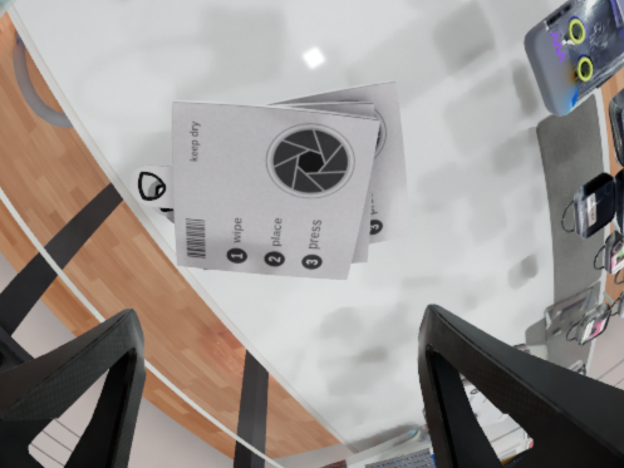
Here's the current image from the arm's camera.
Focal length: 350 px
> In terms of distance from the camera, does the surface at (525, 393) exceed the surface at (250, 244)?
no
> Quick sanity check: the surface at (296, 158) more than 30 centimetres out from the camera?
no
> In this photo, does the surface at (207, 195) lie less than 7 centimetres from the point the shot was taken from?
no
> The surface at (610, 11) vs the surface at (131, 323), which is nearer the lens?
the surface at (131, 323)
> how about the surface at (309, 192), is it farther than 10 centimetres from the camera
yes
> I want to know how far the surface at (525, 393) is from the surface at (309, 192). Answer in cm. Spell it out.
thirteen centimetres
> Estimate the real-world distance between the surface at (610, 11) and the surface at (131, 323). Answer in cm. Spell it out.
thirty-two centimetres
